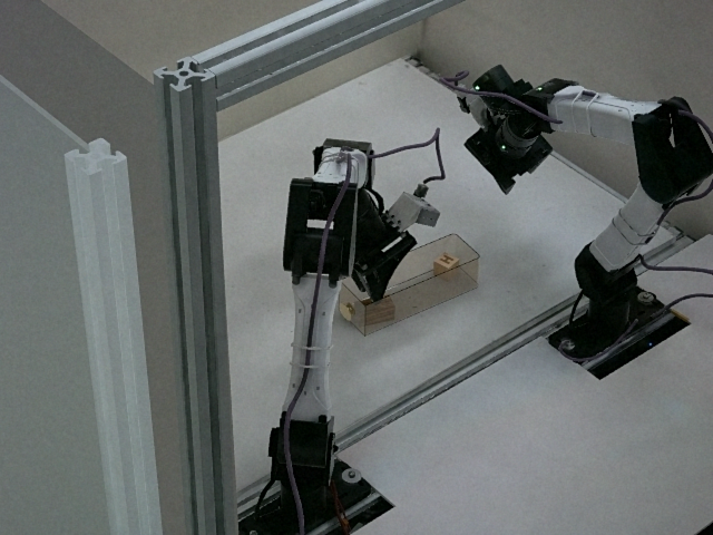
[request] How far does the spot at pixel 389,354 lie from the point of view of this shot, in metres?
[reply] 2.76m
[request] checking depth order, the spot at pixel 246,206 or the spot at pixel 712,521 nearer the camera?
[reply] The spot at pixel 712,521
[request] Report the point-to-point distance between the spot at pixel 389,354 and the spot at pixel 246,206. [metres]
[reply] 0.44m
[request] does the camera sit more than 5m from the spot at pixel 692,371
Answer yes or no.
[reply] No
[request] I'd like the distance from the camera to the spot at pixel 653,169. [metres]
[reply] 2.51m
